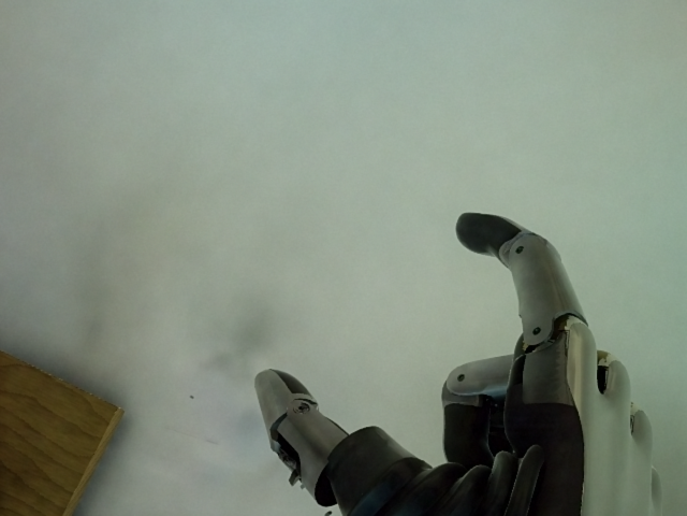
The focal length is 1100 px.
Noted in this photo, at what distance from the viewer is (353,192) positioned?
17.69 inches

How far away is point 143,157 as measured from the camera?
1.491 ft

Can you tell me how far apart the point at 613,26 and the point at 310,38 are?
0.419 ft

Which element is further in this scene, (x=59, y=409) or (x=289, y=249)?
(x=289, y=249)

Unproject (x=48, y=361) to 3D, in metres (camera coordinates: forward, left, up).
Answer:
(0.435, 0.116, -0.041)

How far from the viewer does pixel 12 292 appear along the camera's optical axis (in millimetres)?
442

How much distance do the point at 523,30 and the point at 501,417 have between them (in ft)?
0.660

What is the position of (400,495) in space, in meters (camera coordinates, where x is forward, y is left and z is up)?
(0.263, -0.014, -0.056)

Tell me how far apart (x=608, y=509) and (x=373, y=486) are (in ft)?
0.186

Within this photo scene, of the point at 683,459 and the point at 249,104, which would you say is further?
the point at 249,104

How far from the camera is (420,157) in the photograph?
45.2 cm

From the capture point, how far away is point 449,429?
0.311m

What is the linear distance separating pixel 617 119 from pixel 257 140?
0.149 meters

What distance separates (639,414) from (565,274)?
0.148ft

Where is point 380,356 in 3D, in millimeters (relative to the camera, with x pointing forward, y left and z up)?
(433, -15, -39)

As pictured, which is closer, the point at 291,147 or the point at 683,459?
the point at 683,459

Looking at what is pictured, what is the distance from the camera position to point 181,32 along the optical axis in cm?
46.7

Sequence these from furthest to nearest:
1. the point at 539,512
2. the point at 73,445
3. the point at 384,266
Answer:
the point at 384,266 → the point at 73,445 → the point at 539,512

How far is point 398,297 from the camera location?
439 mm

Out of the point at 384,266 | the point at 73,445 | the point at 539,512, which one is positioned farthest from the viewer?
the point at 384,266

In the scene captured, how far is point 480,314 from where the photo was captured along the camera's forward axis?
1.432 feet

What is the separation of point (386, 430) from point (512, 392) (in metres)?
0.152

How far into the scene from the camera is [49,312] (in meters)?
0.440
